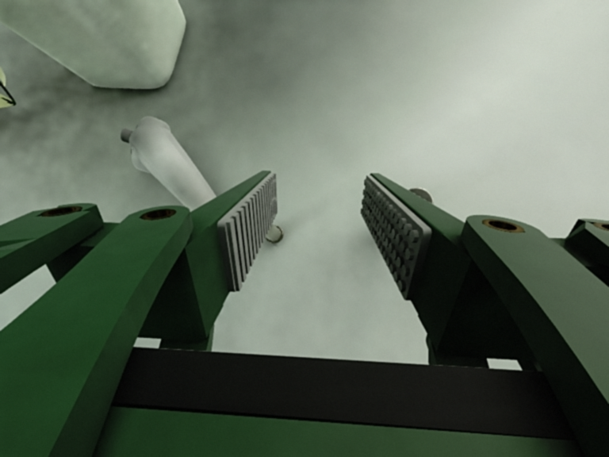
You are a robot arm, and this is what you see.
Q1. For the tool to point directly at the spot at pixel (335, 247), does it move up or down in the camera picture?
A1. Down.

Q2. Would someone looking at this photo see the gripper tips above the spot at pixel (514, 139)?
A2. No.

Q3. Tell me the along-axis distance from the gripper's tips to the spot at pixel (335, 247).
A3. About 7.0 centimeters.

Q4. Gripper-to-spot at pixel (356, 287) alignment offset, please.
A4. 3.7 centimeters right; 9.9 centimeters down.

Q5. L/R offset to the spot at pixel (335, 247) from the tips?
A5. 1.8 centimeters right.

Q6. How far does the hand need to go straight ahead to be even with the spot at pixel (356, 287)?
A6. About 4.7 centimeters.

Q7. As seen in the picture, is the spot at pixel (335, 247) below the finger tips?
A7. Yes.

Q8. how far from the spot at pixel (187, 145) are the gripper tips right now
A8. About 20.9 centimeters.

